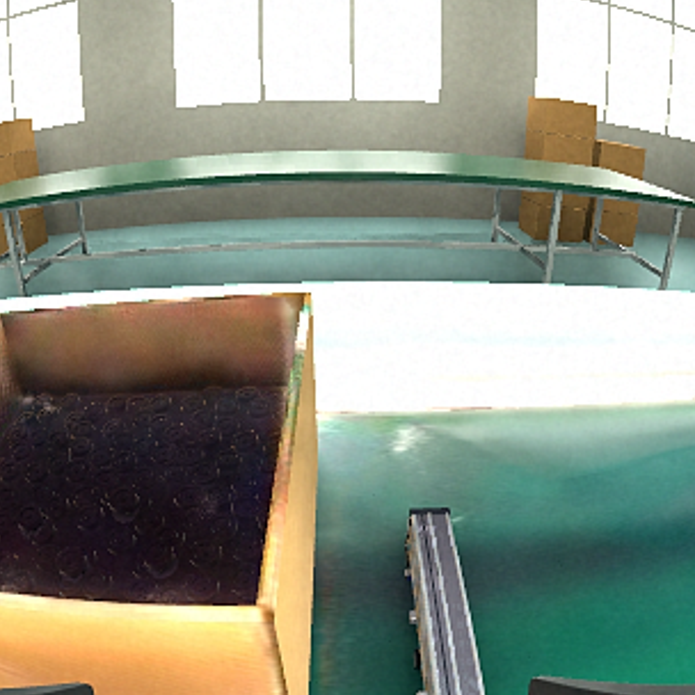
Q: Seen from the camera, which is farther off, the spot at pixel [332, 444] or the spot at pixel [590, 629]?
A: spot at pixel [332, 444]
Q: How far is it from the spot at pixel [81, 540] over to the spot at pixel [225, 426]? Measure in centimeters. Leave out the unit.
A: 15.0
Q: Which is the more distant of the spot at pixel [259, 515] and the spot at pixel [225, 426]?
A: spot at pixel [225, 426]
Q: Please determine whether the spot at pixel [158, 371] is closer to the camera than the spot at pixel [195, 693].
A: No.
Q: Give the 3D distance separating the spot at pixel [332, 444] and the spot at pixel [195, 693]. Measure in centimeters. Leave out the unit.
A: 35.6
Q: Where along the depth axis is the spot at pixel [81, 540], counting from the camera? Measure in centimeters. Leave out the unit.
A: 31.1
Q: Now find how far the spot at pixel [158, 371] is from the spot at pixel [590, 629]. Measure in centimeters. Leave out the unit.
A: 42.4
